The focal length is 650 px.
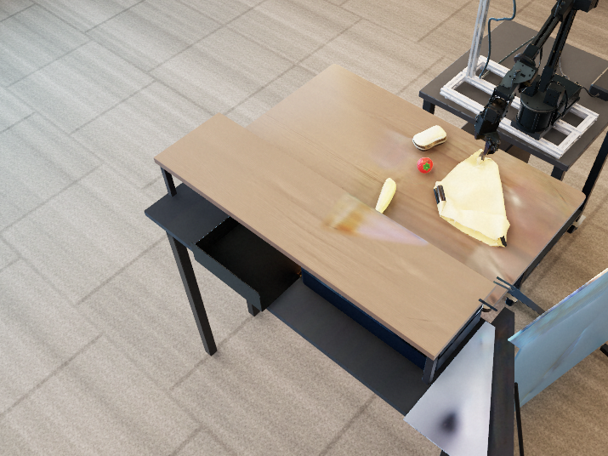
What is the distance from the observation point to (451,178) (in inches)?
62.49

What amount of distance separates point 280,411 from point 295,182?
2.830ft

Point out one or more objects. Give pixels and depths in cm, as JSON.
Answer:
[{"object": "white board", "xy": [453, 396], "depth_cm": 125.7}, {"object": "yellow cloth", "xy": [480, 181], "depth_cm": 156.2}]

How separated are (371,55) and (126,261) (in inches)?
60.78

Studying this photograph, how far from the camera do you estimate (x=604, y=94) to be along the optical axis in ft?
5.869

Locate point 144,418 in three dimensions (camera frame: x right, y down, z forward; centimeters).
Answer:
(-49.4, 58.8, 201.4)

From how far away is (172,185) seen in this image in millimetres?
1609

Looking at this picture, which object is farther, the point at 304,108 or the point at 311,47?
the point at 311,47

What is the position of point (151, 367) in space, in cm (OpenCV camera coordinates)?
(-49.5, 45.6, 212.3)

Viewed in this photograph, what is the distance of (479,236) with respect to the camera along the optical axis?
1.472 meters

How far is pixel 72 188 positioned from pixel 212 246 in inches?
53.38

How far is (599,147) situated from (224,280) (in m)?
1.922

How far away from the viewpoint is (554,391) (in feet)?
6.585

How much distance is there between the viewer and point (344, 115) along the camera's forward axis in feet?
5.762

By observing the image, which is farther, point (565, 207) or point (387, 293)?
point (565, 207)

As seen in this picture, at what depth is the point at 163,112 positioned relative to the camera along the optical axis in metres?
2.931

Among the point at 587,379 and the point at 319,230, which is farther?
the point at 587,379

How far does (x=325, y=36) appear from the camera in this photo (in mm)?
3253
